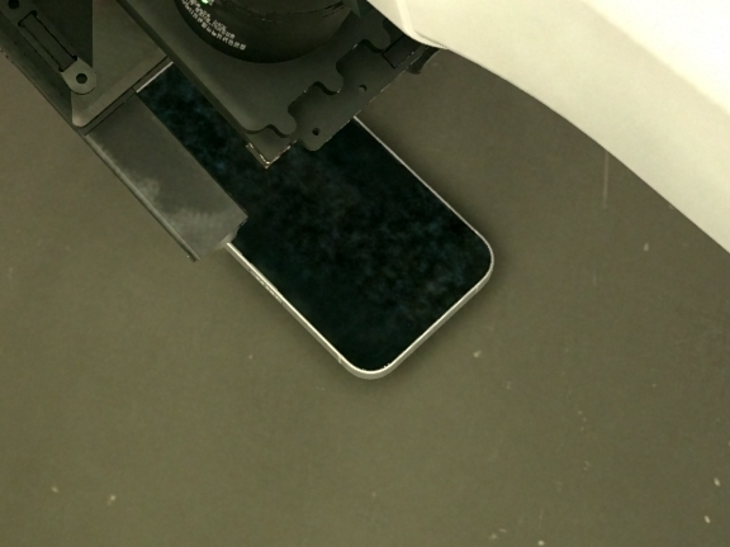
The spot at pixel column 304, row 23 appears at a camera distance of 0.47 meters.
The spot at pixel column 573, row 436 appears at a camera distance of 0.62 meters.
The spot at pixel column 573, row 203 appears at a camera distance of 0.65 meters.
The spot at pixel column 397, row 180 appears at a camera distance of 0.64 meters.
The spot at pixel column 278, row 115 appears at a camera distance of 0.51 meters.
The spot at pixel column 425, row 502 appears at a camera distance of 0.61 meters.
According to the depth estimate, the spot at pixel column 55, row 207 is 0.65 meters from the camera.
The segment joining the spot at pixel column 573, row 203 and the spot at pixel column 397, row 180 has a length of 0.07 meters.
